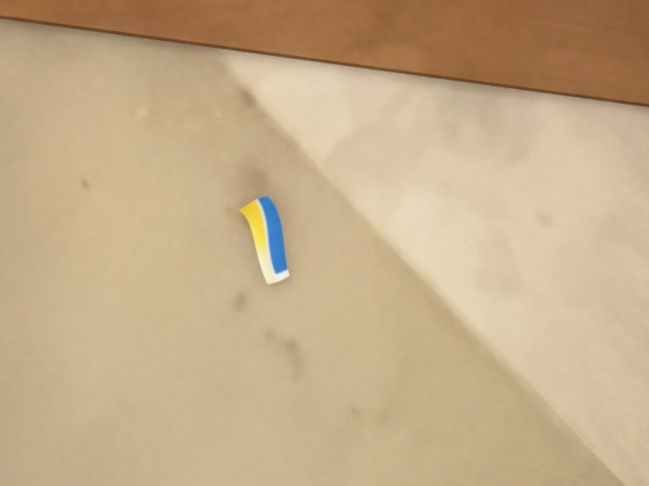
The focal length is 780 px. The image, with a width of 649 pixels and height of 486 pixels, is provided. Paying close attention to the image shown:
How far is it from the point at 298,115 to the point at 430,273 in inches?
5.46

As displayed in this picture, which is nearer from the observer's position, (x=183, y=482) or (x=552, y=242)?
(x=183, y=482)

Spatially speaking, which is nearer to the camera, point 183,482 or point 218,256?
point 183,482

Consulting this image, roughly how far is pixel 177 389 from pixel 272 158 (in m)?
0.162

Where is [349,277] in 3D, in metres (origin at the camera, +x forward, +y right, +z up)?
(0.494, 0.016, -0.022)

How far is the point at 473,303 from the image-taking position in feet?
1.638

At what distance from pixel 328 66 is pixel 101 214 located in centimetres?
18.7

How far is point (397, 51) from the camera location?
55.4 centimetres

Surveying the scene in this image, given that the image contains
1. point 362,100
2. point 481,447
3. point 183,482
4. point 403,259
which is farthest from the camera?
point 362,100

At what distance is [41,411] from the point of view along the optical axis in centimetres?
44.1

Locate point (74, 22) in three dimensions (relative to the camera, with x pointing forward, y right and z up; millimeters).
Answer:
(527, -169, 149)

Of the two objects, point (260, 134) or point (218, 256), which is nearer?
point (218, 256)

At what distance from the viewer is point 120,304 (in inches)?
18.45

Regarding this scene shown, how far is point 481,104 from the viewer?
1.814ft

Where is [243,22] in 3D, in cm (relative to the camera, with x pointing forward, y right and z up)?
(54.5, -5.6, 15.4)

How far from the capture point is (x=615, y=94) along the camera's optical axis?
1.856ft

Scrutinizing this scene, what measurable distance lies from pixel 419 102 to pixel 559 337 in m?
0.185

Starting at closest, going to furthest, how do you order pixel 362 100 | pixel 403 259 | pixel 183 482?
pixel 183 482 < pixel 403 259 < pixel 362 100

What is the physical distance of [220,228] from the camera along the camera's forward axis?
0.494 m

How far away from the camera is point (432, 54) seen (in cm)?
55.7

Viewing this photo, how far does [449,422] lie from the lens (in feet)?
1.543

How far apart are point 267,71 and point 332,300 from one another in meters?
0.169

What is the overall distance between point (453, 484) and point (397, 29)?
31.2 centimetres
